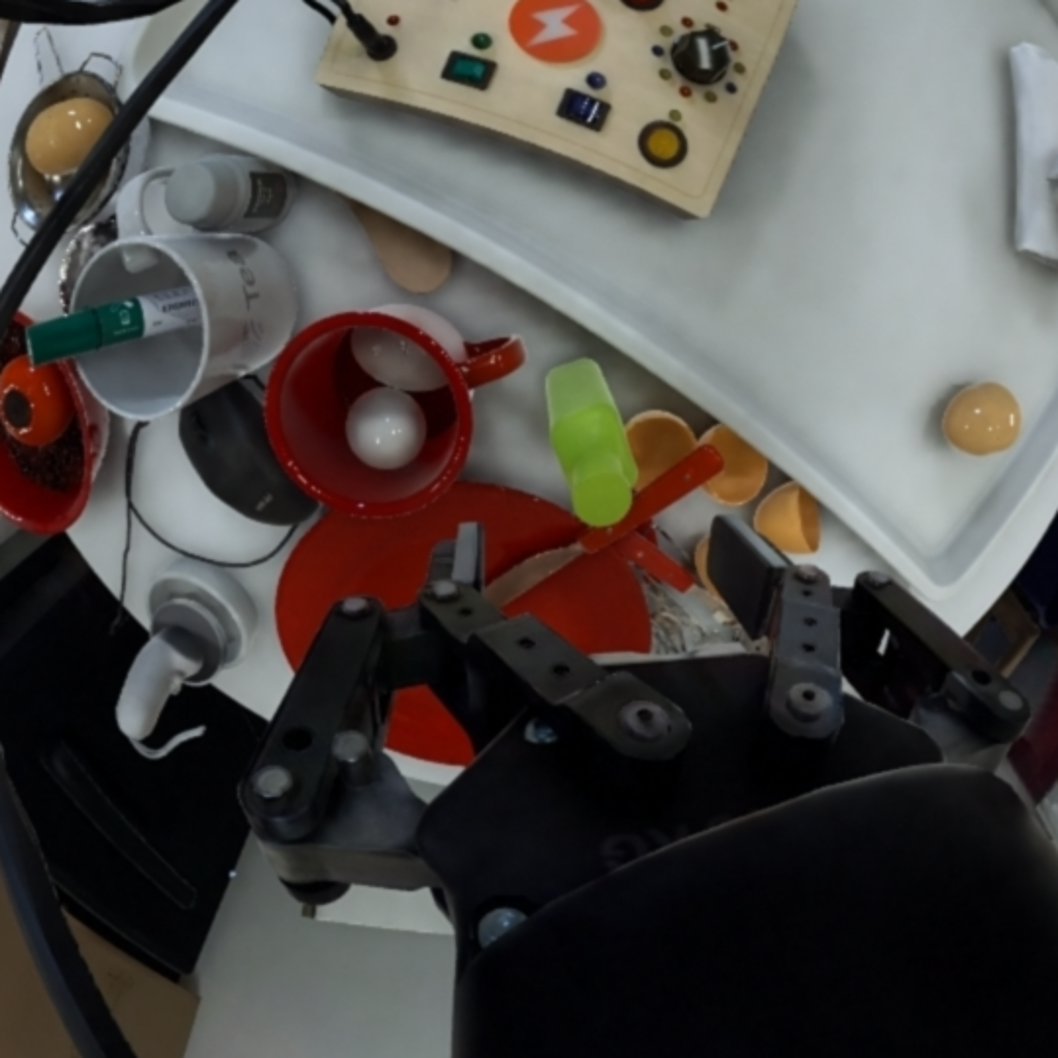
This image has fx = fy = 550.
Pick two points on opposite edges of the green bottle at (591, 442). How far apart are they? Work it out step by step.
Real size: about 3.0 cm
Edge pixels: (555, 455), (625, 431)
Size in pixels = sqrt((625 - 555)^2 + (455 - 431)^2) = 74 px
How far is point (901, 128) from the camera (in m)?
0.19
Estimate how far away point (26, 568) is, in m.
0.57
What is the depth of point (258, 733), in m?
0.96
